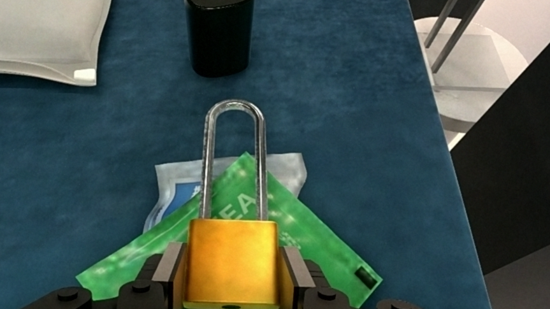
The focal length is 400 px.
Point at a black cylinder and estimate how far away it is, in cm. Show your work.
Location: (214, 28)
Endpoints: (186, 26), (252, 20)
Span in the image = √((252 − 186)² + (26 − 20)²) = 66 px
True span ≈ 3.7 cm
Depth = focal length × true span / span in the image = 400 × 3.7 / 66 = 22.4 cm
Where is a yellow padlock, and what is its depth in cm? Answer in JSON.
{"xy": [236, 267], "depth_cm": 14.6}
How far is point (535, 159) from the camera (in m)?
0.301
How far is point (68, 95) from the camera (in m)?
0.237
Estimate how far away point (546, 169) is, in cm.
28.9
